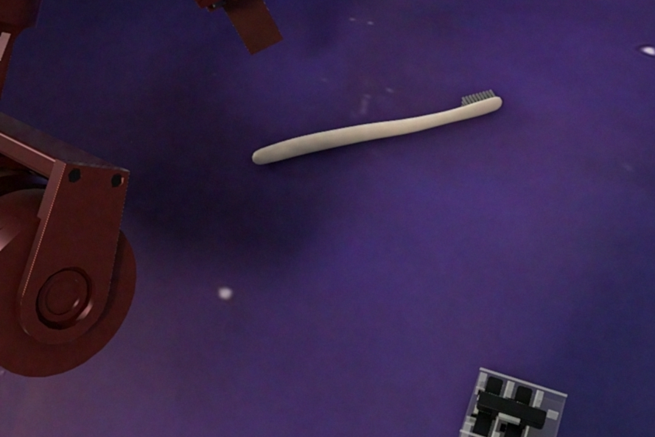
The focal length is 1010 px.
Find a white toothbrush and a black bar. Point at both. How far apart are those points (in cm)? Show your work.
White toothbrush: at (322, 142), depth ≈ 70.5 cm
Black bar: at (519, 411), depth ≈ 56.8 cm
Gap in the image plane ≈ 19.7 cm
Depth gap = 70.5 − 56.8 = 13.7 cm
Straight-line distance = √(gap in the image plane² + depth gap²) = √(19.7² + 13.7²) = 24.0 cm
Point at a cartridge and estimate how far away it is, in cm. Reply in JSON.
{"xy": [485, 428], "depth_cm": 56.8}
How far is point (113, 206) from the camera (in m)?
0.375
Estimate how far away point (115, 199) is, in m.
0.375
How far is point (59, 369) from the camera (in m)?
0.382
